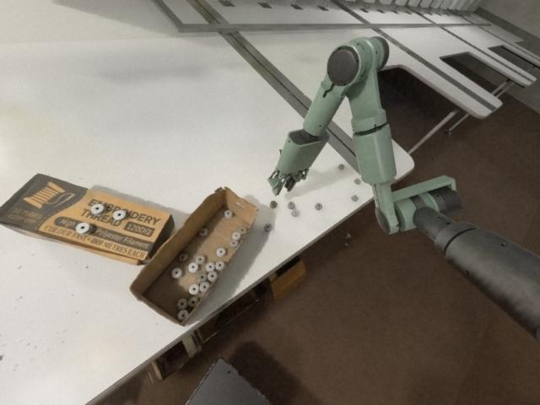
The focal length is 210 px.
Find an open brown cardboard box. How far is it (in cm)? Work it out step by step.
Location: (145, 289)
Endpoints: (172, 236), (223, 272)
Span in the image = √((223 − 172)² + (272 − 236)²) = 62 px
Actual span ≈ 13.3 cm
Depth = focal length × actual span / span in the image = 210 × 13.3 / 62 = 45.0 cm
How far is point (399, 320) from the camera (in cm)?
143.5
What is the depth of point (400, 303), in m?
1.501
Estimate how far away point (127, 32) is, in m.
0.954
